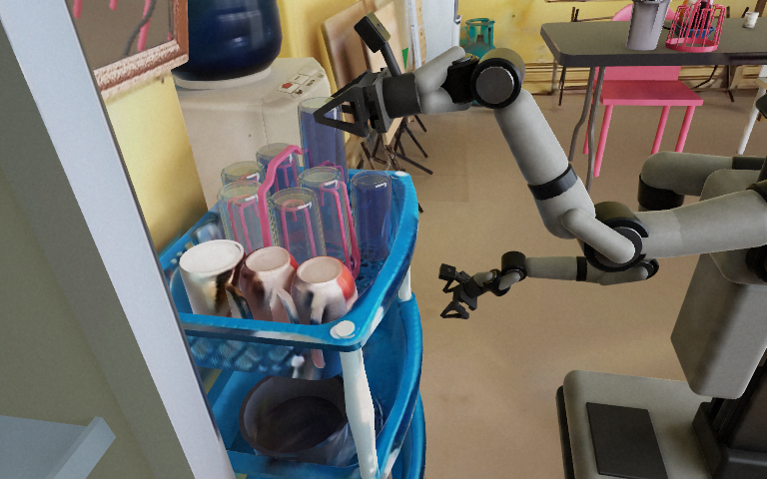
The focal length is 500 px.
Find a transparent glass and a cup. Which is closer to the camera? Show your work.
Transparent glass: at (369, 238), depth ~ 79.1 cm
Cup: at (210, 279), depth ~ 59.9 cm
Comparison: 59.9 < 79.1
Closer to the camera: cup
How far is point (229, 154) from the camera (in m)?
0.920
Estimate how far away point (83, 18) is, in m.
0.543
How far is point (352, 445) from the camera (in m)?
0.774
